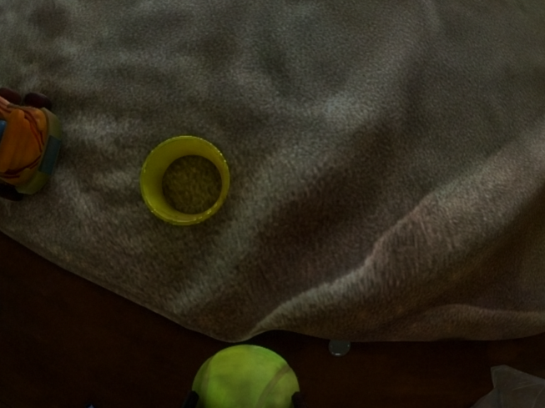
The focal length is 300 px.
wrist cam says up or down from the tool axis for the yellow hollow cylinder near (160, 204)? up
From the jaws, how far left or right is the yellow hollow cylinder near (160, 204), in mm? left: 61 mm
How far are the pincers' tips from the clear plastic bag near (525, 397), in mm? 310 mm
Suppose you drive the end effector forward by 100 mm. Would you still come up short of the yellow hollow cylinder near (160, 204)? (yes/no) no
